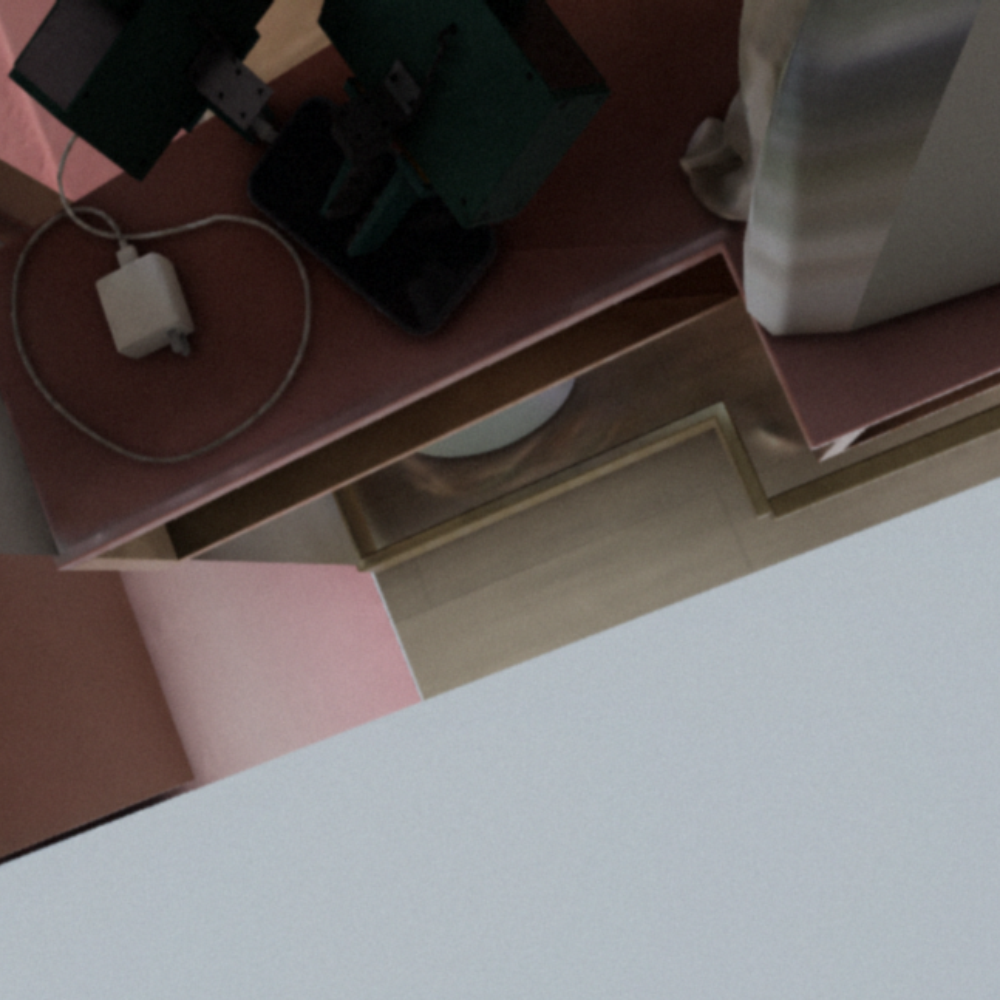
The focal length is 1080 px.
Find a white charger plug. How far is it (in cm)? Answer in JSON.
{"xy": [150, 283], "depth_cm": 71.7}
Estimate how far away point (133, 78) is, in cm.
57.5
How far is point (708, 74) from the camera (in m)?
0.632
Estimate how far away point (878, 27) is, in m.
0.328
